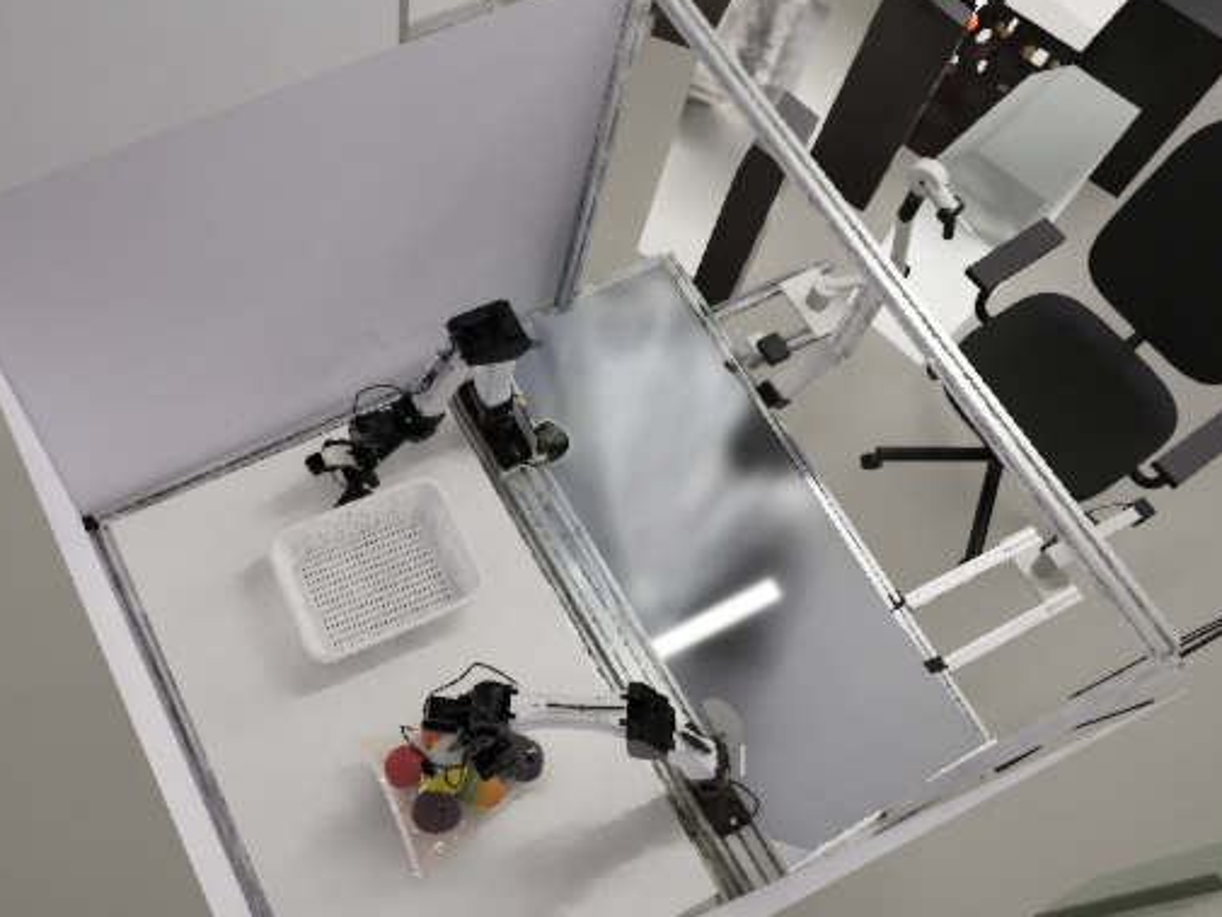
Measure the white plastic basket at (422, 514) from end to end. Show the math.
Physical size ≈ 35.3 cm
Opposite edges: (285, 604), (464, 531)
Apparent size = √((464 - 285)² + (604 - 531)²) = 193 px
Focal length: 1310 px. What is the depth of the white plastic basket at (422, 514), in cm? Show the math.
Depth = focal length × physical size / apparent size = 1310 × 35.3 / 193 = 239.6 cm
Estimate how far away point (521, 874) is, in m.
2.269
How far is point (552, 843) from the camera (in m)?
2.296
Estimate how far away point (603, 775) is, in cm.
235.3
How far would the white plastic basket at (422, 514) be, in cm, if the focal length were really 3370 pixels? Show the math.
Depth = focal length × physical size / apparent size = 3370 × 35.3 / 193 = 616.4 cm
